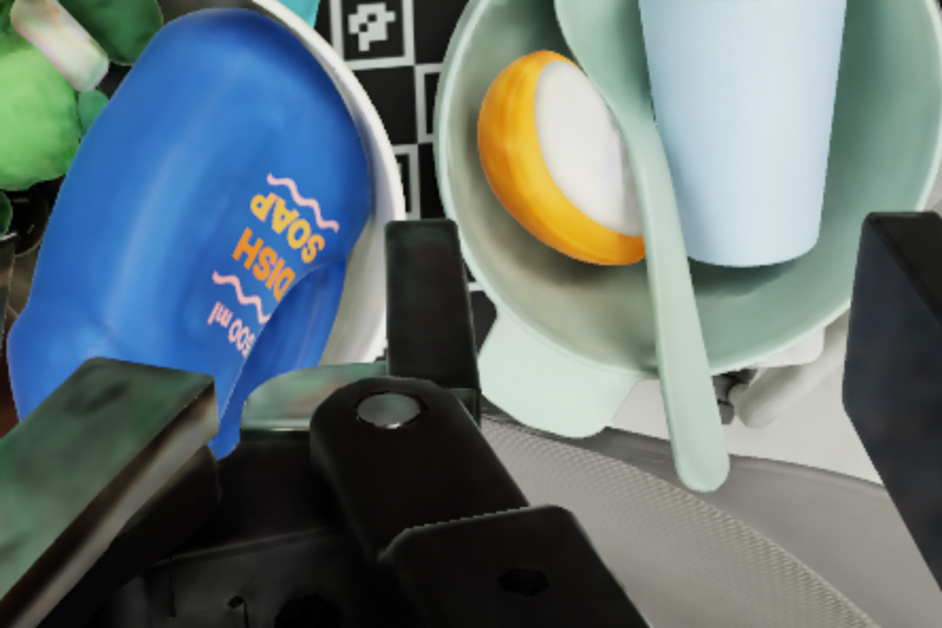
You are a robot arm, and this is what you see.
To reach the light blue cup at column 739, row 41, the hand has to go right.
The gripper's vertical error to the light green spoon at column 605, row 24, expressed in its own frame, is 0.042 metres down.
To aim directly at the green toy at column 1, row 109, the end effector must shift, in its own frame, down.
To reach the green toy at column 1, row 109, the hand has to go left.
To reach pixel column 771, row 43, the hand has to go right.
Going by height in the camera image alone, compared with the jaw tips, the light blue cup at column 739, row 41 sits higher.
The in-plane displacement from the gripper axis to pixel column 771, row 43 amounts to 0.062 metres right and 0.036 metres down.
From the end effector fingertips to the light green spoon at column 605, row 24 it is 0.256 metres.
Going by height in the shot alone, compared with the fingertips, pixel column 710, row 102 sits higher.
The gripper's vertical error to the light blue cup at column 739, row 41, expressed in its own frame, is 0.036 metres down.
